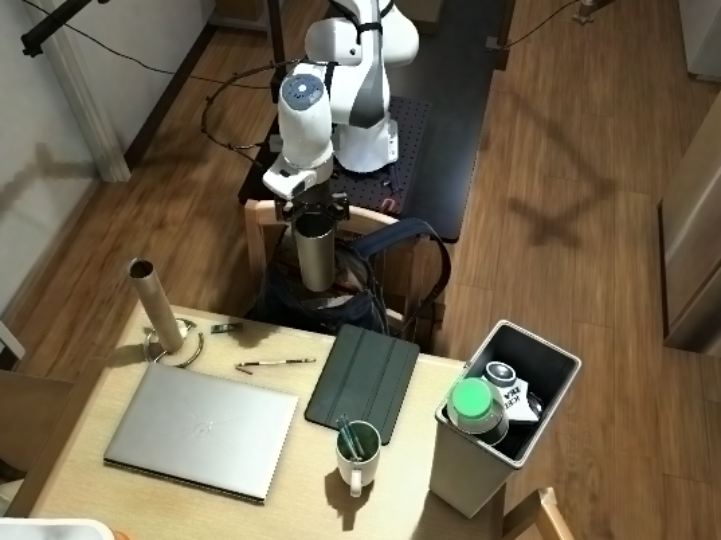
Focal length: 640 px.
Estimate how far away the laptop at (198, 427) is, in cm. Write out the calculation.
Physical size ≈ 34.6 cm
Endpoints: (126, 409), (281, 449)
Size in pixels = √((281 − 126)² + (449 − 409)²) = 160 px
Distance = focal length × physical size ÷ size in pixels = 640 × 34.6 ÷ 160 = 138.4 cm
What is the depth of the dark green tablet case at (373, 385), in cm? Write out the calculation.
Physical size ≈ 18.9 cm
Endpoints: (322, 369), (404, 396)
Size in pixels = √((404 − 322)² + (396 − 369)²) = 86 px
Distance = focal length × physical size ÷ size in pixels = 640 × 18.9 ÷ 86 = 140.7 cm
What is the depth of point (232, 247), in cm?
261.8
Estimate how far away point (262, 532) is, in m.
1.231
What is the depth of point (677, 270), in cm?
233.5
